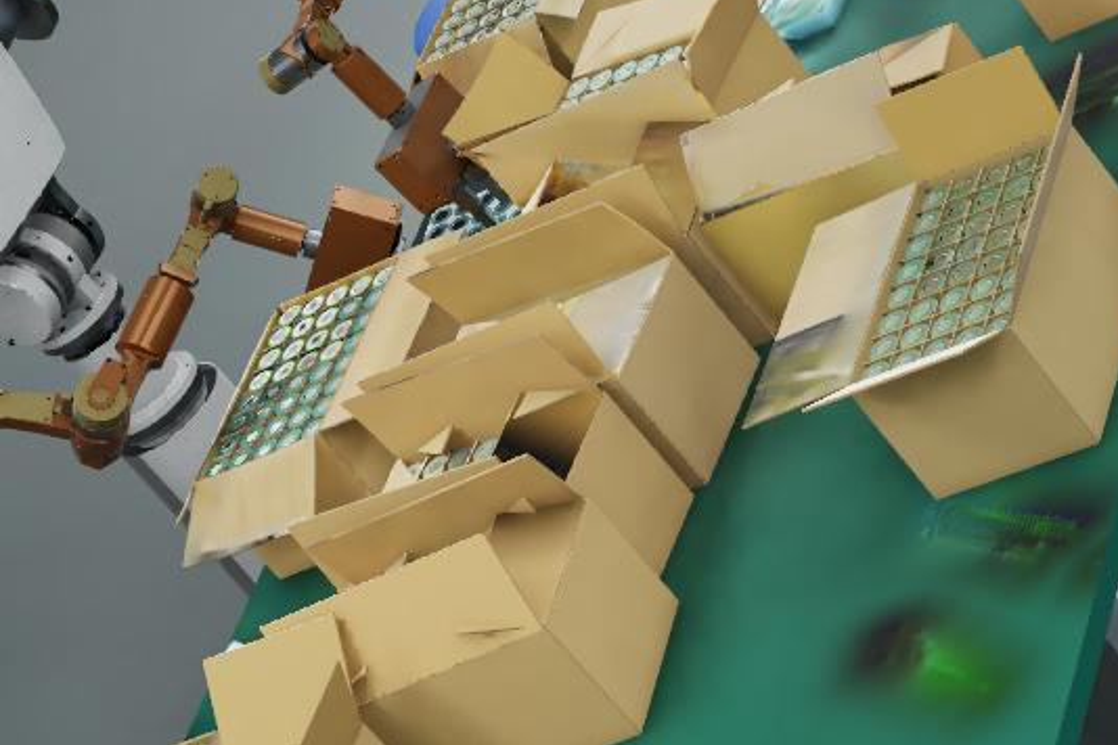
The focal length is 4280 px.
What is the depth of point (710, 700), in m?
4.054
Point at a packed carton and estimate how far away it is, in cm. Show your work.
Location: (1068, 360)
Edge pixels: (908, 466), (1047, 90)
Size in the image = √((1047 − 908)² + (466 − 90)²) = 401 px
Real size ≈ 39.0 cm
Depth = focal length × real size / size in the image = 4280 × 39.0 / 401 = 416.3 cm
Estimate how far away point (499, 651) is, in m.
4.051
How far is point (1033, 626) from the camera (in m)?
3.813
